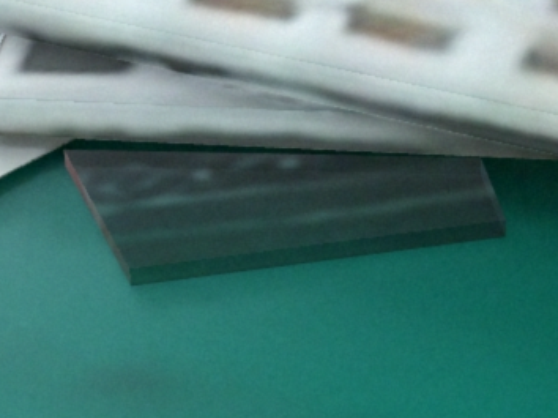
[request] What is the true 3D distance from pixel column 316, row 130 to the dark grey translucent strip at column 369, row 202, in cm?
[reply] about 2.1 centimetres
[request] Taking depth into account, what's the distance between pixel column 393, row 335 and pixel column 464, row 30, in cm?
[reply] about 7.5 centimetres
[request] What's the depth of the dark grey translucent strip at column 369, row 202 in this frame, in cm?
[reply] about 52.1 centimetres
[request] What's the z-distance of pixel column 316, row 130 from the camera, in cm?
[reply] about 52.2 centimetres
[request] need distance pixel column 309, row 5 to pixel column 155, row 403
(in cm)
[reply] about 11.0 centimetres
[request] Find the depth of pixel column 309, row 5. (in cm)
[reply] about 52.7 centimetres
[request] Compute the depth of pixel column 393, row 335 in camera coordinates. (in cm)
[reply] about 48.9 centimetres
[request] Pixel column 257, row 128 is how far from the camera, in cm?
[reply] about 52.5 centimetres
